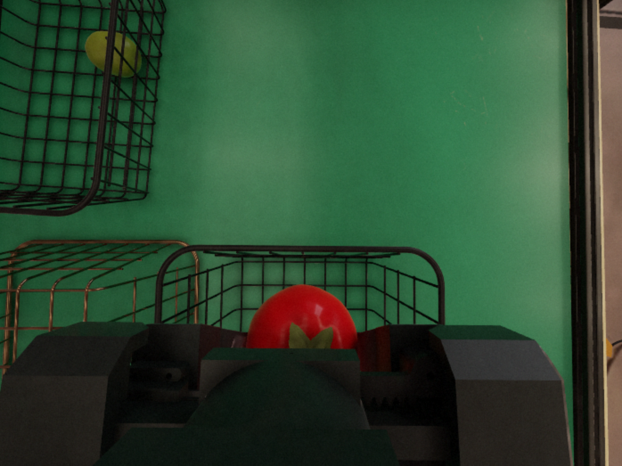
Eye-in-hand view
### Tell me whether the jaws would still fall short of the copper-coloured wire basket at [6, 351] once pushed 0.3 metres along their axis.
no

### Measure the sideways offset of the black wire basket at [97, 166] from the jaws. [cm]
Roughly 15.9 centimetres to the left.

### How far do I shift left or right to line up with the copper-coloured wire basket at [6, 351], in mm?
Best guess: 350 millimetres to the left.

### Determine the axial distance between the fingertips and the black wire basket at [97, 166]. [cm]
Around 0.8 centimetres to go.

